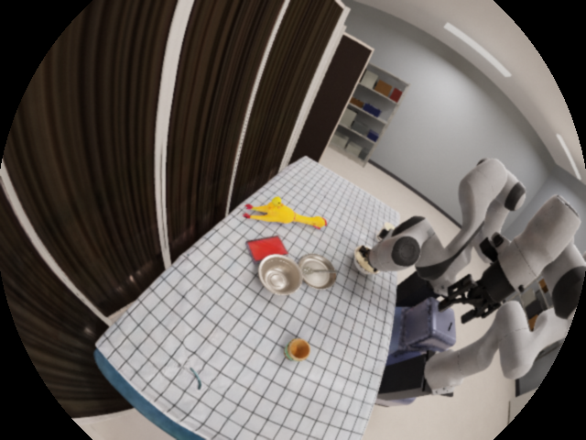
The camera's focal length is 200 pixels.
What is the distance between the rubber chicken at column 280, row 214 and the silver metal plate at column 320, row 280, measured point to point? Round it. ~11 inches
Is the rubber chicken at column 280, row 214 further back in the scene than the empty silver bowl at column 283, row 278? Yes
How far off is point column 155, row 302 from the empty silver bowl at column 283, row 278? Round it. ~15 inches
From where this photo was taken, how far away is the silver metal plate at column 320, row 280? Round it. ~26 inches
